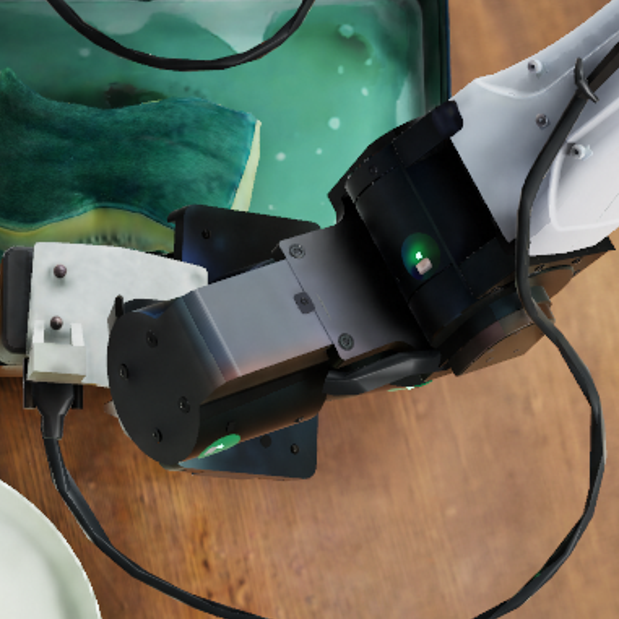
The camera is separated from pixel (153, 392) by 1.56 m.
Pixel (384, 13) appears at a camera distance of 1.84 m.
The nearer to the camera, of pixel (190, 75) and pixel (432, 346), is pixel (432, 346).
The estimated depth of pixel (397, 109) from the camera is 1.83 m.
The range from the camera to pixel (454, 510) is 1.79 m.
